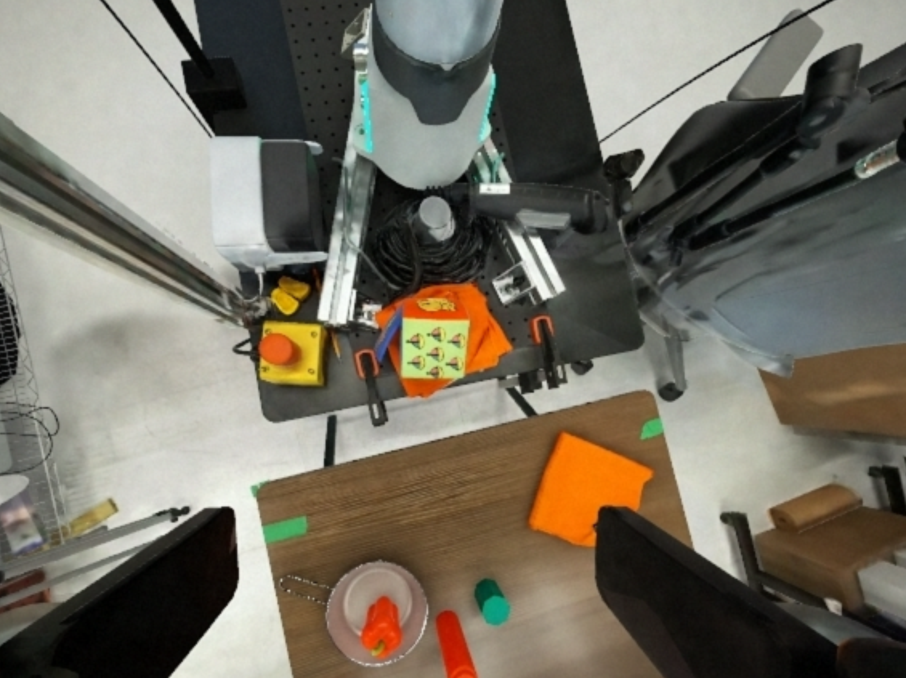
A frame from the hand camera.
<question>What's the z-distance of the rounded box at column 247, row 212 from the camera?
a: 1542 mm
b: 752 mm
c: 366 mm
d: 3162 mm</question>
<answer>c: 366 mm</answer>
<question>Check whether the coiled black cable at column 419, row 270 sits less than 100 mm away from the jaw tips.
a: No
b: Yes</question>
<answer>a: No</answer>
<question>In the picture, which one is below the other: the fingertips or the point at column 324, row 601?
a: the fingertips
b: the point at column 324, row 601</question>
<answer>b: the point at column 324, row 601</answer>
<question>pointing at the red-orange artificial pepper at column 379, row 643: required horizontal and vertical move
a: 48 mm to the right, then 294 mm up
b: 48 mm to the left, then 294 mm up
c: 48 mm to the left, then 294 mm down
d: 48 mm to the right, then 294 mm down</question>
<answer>c: 48 mm to the left, then 294 mm down</answer>
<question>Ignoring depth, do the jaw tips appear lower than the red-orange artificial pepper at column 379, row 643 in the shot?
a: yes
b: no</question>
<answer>b: no</answer>
